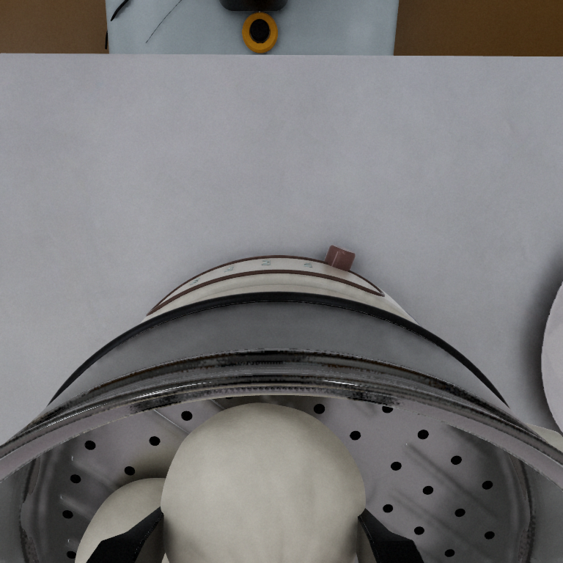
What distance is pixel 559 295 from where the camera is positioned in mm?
306

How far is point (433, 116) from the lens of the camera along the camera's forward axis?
290 millimetres

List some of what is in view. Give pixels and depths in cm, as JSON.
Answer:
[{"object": "cream electric pot", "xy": [285, 270], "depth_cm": 23.9}]

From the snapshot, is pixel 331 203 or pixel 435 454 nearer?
pixel 435 454

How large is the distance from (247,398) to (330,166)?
201 mm

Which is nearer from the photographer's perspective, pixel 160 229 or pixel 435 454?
pixel 435 454

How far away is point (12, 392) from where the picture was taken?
350 millimetres

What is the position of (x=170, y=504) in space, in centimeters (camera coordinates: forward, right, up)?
(12.1, -3.7, -7.4)

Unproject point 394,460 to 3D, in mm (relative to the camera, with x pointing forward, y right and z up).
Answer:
(191, 59, -94)

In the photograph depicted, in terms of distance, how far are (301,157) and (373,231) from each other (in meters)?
0.087

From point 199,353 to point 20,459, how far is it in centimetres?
6.1

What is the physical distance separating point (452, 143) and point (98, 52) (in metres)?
1.002

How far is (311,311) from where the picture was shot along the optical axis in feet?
0.521

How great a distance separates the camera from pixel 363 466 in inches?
7.53

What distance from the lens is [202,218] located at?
31.0 cm

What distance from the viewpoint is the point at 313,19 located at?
27.56 inches

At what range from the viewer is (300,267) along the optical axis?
258mm

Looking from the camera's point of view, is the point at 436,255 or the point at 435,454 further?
the point at 436,255
